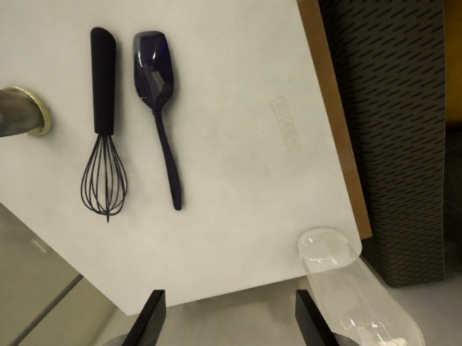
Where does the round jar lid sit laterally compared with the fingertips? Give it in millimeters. Left: 277 mm
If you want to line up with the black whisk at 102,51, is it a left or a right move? Left
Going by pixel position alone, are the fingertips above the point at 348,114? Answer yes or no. No
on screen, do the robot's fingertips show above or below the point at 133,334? Above
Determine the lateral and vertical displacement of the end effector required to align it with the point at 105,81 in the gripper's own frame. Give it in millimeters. Left: 155 mm, up: 188 mm
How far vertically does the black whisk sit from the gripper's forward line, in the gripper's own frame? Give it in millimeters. Up: 217 mm
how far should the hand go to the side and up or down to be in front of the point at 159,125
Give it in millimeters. Left: 96 mm, up: 138 mm
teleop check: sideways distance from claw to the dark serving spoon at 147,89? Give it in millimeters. Left: 100 mm
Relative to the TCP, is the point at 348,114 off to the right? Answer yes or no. Yes
